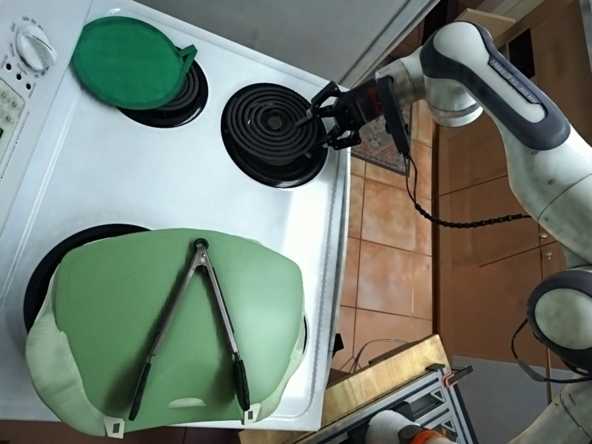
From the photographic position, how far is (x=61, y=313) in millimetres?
357

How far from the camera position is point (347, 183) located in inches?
35.24

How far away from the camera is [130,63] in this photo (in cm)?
66.7

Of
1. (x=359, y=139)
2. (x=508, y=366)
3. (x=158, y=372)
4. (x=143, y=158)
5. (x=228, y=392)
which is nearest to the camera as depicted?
(x=158, y=372)

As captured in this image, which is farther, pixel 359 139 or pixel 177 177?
pixel 359 139

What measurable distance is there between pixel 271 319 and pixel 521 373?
1463mm

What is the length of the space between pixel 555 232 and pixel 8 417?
79.0 cm

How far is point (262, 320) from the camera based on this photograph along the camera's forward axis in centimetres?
42.4

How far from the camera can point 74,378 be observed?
1.124 ft

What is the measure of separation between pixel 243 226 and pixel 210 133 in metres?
0.201

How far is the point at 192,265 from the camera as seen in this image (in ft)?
1.320

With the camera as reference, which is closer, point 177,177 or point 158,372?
point 158,372

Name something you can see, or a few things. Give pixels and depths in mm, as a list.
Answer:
- large coil stove burner (276, 120): 747 mm
- small coil stove burner (190, 76): 716 mm
- green round lid (138, 61): 674 mm
- stove knob (30, 39): 435 mm

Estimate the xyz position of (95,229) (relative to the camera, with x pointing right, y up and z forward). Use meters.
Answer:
(-0.332, -0.013, 0.592)

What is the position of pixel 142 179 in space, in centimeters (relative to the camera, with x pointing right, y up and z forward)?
(-27.8, 7.7, 64.6)

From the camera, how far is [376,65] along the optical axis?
1102 mm

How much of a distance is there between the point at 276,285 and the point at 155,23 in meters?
0.616

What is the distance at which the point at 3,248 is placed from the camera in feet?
1.768
